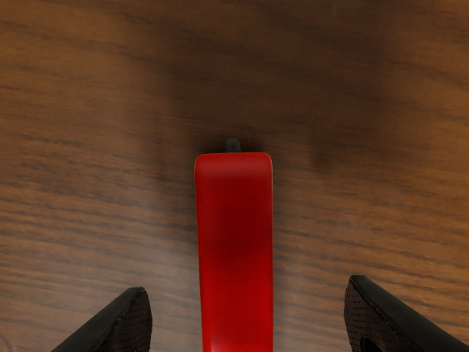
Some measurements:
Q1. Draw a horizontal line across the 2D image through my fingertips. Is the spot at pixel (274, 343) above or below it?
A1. below

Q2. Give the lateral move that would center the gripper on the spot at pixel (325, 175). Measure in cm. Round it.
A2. right 3

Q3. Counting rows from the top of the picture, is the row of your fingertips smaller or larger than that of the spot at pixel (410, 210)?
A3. larger

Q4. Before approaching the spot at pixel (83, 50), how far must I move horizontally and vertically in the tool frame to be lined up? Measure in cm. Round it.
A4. left 6 / up 6

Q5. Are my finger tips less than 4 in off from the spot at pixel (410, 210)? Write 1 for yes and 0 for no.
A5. 1

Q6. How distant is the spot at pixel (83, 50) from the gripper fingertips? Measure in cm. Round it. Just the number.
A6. 10

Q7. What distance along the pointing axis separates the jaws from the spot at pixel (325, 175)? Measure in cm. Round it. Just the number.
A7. 4

